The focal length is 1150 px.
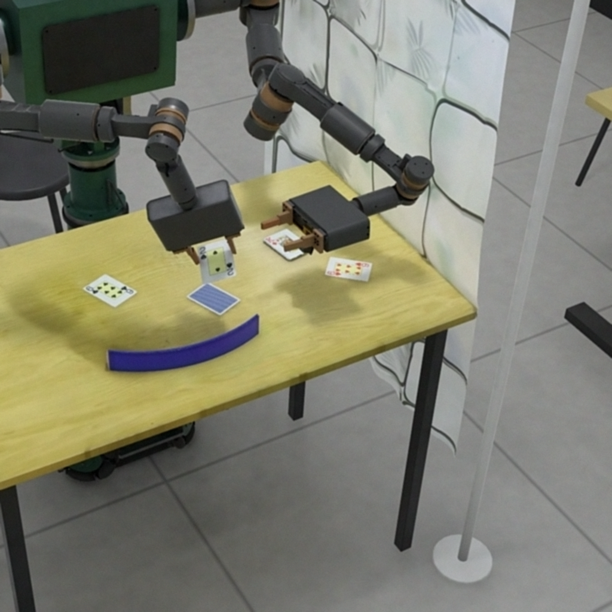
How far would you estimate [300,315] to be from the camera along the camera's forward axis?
7.106 ft

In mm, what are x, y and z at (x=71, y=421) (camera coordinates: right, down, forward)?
(-392, 193, 1917)

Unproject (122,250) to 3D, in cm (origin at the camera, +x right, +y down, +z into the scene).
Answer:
(-36.7, -11.2, 229.7)

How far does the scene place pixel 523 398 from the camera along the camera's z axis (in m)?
3.106

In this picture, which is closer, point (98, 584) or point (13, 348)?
point (13, 348)

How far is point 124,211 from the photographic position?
252.1 centimetres

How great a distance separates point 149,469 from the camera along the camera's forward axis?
9.303 ft

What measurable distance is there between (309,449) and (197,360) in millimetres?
939

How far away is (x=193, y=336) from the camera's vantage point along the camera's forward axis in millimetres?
2102

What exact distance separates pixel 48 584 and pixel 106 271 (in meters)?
0.778

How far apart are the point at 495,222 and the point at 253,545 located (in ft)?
5.117

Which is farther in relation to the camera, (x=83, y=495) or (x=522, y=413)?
(x=522, y=413)

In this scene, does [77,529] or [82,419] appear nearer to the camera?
[82,419]

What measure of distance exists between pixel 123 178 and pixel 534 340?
147.9 cm

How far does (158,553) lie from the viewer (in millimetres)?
2637

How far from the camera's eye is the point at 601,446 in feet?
9.777

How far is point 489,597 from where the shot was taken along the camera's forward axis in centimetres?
258.8
